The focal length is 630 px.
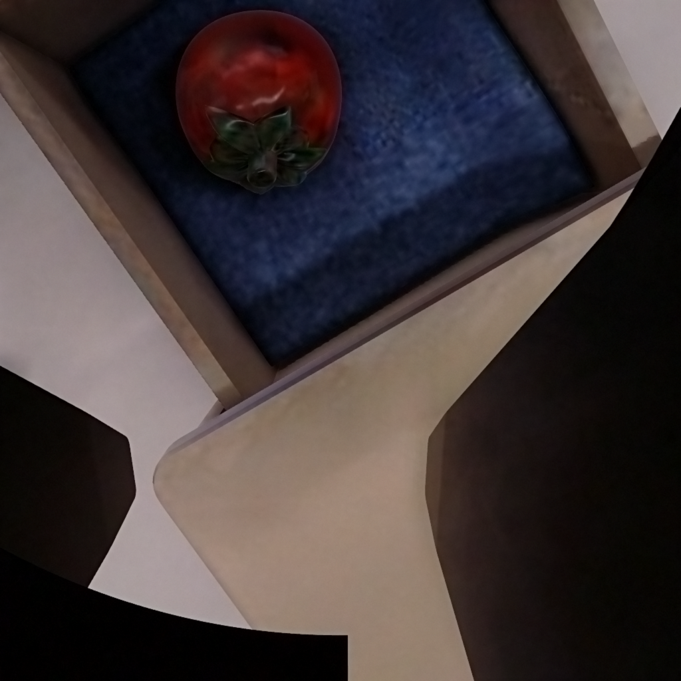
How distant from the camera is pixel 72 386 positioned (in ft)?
0.772

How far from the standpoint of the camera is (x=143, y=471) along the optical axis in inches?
9.55

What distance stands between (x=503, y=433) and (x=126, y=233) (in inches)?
4.06

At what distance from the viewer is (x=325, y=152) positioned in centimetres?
15.8

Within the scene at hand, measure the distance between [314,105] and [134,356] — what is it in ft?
0.421

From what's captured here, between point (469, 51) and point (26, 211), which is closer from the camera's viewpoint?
point (469, 51)

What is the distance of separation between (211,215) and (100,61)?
49mm

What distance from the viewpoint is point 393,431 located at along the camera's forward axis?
0.426ft

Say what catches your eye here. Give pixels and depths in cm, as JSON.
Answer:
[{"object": "red tomato", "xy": [255, 86], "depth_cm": 13.8}]

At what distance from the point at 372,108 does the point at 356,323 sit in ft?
0.202

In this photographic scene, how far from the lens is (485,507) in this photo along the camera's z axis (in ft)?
0.228

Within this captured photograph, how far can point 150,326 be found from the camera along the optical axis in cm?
23.1

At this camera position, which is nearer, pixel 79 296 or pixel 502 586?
pixel 502 586

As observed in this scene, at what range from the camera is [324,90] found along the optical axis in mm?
144

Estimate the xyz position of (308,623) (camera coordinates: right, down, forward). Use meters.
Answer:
(-0.007, 0.062, 0.139)

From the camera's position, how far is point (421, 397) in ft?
0.421

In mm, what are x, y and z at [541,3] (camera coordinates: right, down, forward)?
(43, -72, 136)

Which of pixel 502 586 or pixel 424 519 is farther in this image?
pixel 424 519
